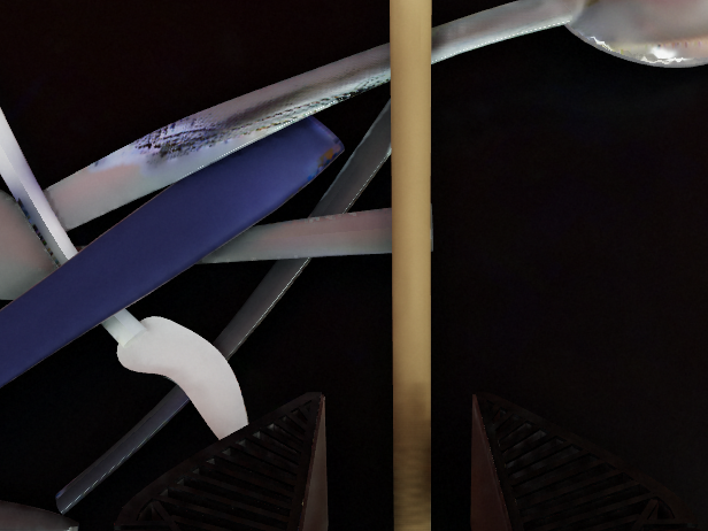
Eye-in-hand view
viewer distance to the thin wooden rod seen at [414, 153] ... 172 millimeters
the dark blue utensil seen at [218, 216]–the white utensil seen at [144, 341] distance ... 30 millimeters
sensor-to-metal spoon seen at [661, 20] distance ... 187 millimeters
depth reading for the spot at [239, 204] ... 183 millimeters
